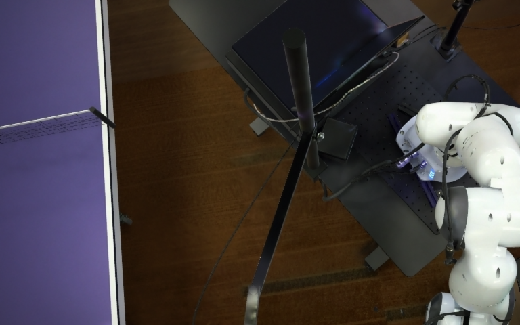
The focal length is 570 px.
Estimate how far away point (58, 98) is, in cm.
197.1
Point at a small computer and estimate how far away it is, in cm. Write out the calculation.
Location: (338, 142)
Opposite edges: (329, 159), (342, 121)
Span in pixels = √((342 - 329)² + (159 - 121)²) = 40 px
True span ≈ 11.9 cm
Depth = focal length · true span / span in pixels = 570 · 11.9 / 40 = 169.6 cm
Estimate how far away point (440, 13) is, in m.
2.676
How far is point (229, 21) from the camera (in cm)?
188.6
